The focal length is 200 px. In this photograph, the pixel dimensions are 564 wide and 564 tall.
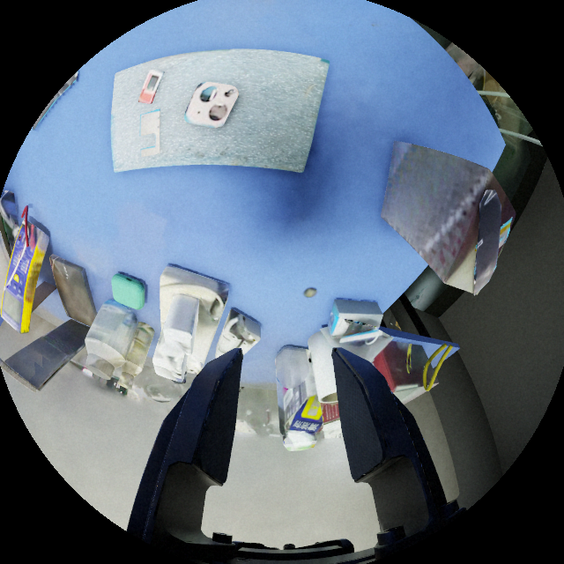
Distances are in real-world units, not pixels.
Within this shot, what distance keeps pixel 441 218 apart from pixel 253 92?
160mm

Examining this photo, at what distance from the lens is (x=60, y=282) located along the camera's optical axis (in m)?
0.181

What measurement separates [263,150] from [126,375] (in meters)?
0.313

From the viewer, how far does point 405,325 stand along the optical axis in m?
1.181

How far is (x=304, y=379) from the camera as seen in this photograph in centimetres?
28.0

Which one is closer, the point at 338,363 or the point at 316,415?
the point at 338,363

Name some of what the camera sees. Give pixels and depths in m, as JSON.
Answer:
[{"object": "long cream-white block", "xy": [179, 352], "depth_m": 0.171}, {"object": "light grey sheet", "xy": [272, 89], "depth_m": 0.101}]

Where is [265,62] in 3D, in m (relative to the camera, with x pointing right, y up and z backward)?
(-0.012, 0.160, -0.084)

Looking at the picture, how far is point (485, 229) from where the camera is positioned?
7.5 cm

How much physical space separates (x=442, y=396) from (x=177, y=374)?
135.8 cm

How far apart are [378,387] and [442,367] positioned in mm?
1586

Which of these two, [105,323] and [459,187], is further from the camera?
[105,323]

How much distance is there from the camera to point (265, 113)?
4.48 inches

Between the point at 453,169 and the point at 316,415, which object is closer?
the point at 453,169

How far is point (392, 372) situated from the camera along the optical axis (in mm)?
286

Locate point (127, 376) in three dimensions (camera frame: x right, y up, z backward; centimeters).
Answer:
(-21.3, -13.0, -20.0)

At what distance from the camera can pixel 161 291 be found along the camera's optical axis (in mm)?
192

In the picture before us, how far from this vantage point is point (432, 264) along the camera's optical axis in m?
0.117
